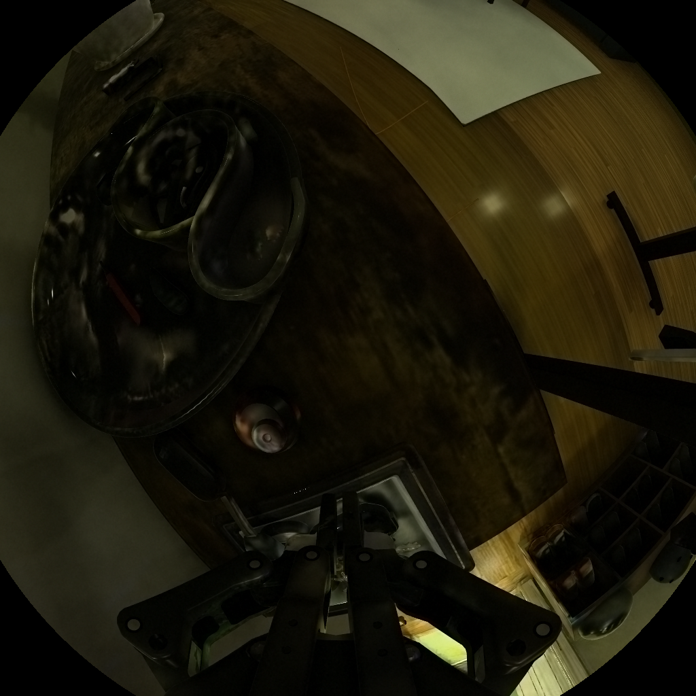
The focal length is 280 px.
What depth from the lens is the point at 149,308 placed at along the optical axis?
0.582ft

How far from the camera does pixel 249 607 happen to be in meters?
0.067

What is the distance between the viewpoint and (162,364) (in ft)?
0.566

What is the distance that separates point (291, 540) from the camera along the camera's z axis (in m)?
0.089

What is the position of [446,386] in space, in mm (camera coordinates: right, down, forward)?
(66, 26, 179)

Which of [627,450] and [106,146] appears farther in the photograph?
[627,450]

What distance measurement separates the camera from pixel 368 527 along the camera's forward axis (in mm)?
167

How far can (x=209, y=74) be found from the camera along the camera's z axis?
0.170m

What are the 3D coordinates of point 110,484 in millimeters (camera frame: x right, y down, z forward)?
(-216, 124, 169)

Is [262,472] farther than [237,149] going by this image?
Yes

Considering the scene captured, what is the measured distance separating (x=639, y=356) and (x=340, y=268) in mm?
394

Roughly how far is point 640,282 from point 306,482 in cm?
171.8

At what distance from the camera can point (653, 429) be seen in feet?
0.912

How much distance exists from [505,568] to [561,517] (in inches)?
15.64

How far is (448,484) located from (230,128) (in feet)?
0.937

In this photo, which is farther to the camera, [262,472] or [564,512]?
[564,512]

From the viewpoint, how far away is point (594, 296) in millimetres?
872
